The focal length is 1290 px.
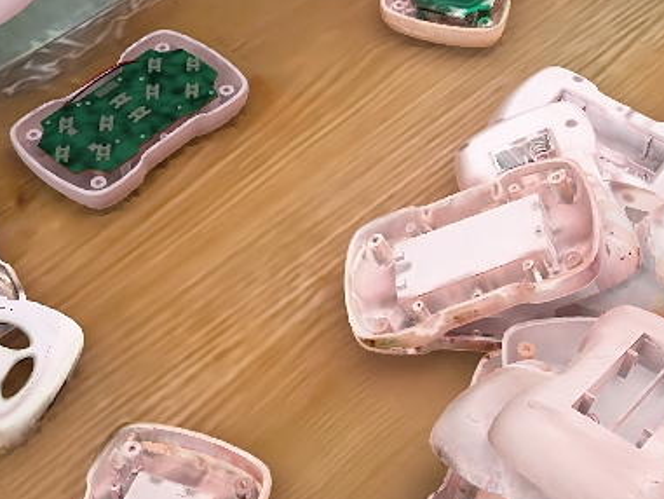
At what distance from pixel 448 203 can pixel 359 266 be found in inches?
1.51

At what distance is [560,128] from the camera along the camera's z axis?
46.3 centimetres

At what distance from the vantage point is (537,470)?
1.132 ft

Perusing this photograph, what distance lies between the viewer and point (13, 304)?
1.458 ft

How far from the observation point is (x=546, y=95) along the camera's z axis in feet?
1.667

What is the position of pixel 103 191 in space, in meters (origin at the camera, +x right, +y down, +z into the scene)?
(-0.083, -0.021, 0.482)

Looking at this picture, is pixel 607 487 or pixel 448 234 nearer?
pixel 607 487

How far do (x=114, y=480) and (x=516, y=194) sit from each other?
0.522 feet

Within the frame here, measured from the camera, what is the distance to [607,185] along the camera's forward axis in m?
0.458

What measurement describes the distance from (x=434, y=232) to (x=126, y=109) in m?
0.143

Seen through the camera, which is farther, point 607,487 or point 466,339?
point 466,339

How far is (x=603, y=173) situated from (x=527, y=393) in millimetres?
150

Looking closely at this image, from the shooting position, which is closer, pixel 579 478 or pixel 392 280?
pixel 579 478

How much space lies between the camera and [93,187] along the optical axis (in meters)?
0.487

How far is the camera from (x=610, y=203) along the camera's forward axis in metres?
0.433

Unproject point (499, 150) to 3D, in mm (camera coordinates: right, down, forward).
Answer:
(61, -36, 470)

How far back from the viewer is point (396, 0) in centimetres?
55.0
